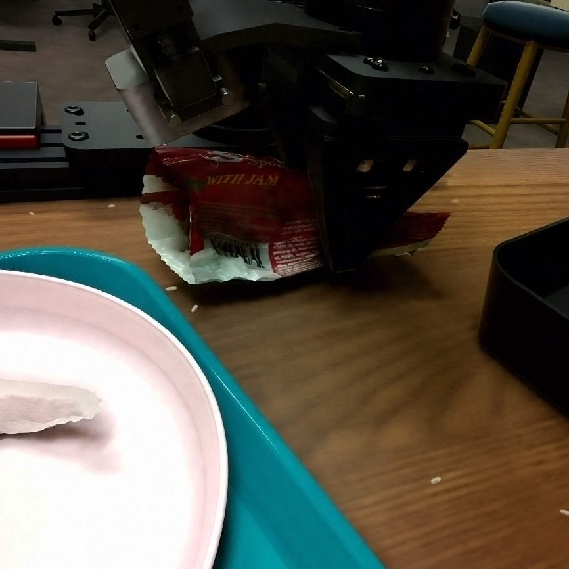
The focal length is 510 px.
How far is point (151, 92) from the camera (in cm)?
17.0
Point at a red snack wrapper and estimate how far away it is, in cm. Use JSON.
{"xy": [190, 209], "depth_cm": 22.0}
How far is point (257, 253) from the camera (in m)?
0.245
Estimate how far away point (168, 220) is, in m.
0.243
